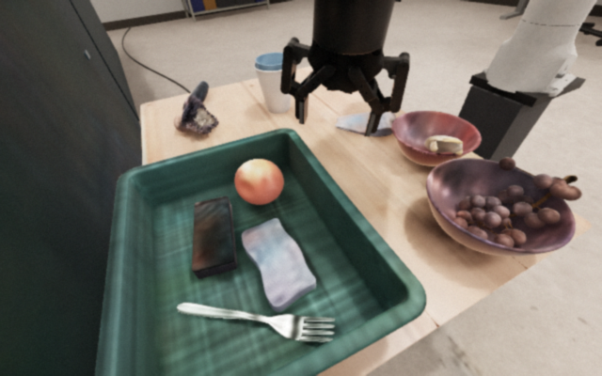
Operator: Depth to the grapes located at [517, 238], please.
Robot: 0.307 meters
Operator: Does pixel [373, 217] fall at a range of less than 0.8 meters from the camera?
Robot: yes
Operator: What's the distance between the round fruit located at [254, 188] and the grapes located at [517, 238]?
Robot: 0.344 meters
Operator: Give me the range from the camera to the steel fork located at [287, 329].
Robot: 0.272 meters
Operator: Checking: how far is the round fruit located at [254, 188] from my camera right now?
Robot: 0.357 meters
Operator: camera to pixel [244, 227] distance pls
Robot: 0.378 meters
